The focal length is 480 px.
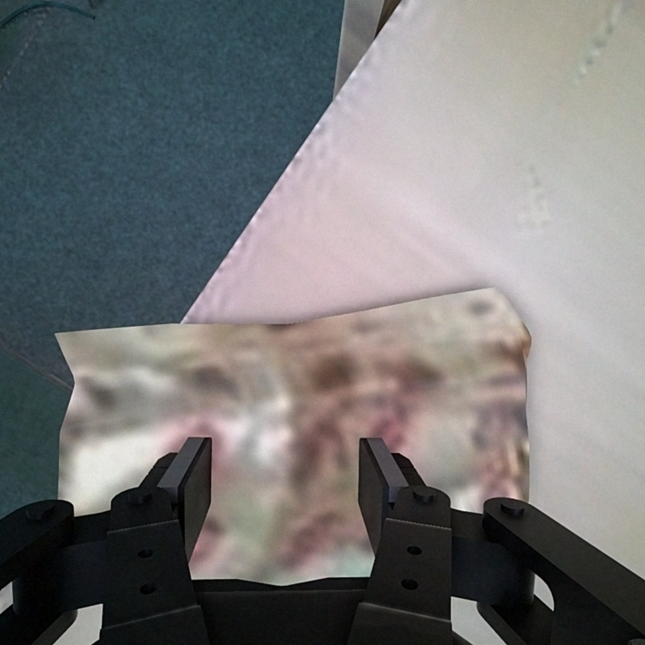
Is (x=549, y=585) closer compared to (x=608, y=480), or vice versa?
(x=549, y=585)

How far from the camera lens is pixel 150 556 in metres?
0.078

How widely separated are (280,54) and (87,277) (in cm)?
53.8

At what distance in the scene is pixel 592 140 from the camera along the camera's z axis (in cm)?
16.0

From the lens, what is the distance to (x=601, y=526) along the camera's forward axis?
6.83 inches

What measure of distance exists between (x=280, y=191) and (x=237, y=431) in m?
0.078

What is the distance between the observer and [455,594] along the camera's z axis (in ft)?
0.341

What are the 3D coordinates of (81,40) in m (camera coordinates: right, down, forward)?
(-0.425, -0.497, 0.845)

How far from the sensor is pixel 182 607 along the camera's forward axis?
65mm

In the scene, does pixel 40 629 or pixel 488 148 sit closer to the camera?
pixel 40 629

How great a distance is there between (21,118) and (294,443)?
96.5cm

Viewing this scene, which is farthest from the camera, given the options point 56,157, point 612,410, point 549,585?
point 56,157

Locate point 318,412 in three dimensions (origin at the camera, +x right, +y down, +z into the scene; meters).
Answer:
(-0.001, 0.028, 0.151)

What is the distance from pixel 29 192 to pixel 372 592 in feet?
3.279

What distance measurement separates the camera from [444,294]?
162 millimetres

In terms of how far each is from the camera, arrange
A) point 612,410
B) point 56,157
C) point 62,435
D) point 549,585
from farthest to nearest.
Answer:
point 56,157, point 612,410, point 62,435, point 549,585

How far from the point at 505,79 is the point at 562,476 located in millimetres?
138

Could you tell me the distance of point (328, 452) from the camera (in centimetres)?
15.2

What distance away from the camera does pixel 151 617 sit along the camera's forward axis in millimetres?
60

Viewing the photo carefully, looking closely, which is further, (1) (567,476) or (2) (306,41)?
(2) (306,41)

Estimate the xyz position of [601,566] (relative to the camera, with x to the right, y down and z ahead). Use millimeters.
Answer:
(50, 43, 85)

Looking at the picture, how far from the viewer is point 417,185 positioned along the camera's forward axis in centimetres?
15.8

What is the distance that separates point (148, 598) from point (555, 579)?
6.9cm
